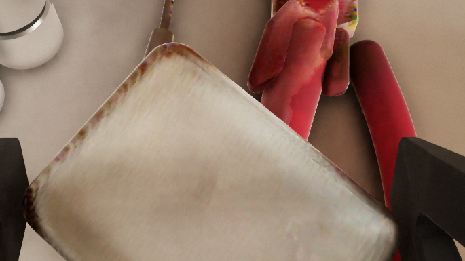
> Measure the gap from the fingertips to the screwdriver. Answer in millimetres. Format: JSON
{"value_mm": 109}
